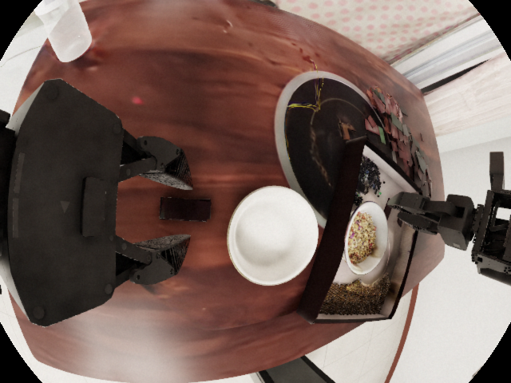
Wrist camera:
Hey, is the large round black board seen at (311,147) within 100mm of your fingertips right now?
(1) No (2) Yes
1
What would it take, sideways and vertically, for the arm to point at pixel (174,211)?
20mm to the left; 0mm up
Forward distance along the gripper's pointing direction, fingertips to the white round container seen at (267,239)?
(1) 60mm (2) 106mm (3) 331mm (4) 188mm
1
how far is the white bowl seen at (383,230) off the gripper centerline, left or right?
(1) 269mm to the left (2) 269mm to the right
2
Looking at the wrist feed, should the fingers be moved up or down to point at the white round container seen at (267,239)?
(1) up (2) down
2
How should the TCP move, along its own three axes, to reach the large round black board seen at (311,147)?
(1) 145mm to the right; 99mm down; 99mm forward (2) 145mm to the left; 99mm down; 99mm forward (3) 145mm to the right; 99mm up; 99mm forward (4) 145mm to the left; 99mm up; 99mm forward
3
